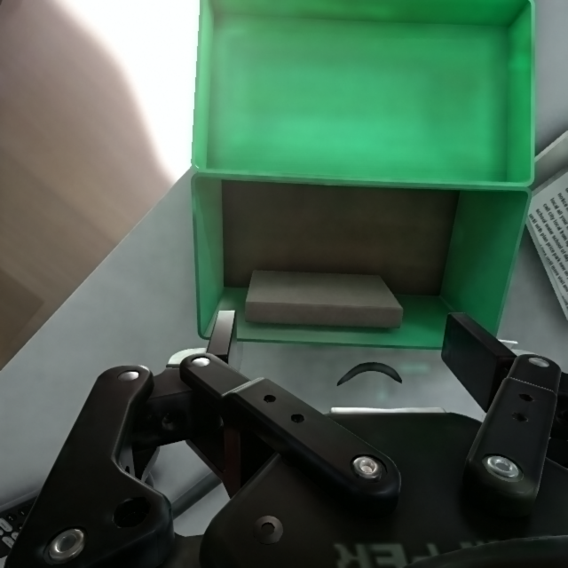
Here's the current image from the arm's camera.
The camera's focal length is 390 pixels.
To be level with the surface at (132, 343), the gripper must still advance 7.5 cm.
To be level with the surface at (325, 124), the gripper must still advance 3.1 cm.
To be level with the surface at (422, 25), the gripper must still advance 4.8 cm.
For the fingers to point right at the surface at (422, 25), the wrist-cam view says move up.
With respect to the fingers, the surface at (132, 343) is located on the left.
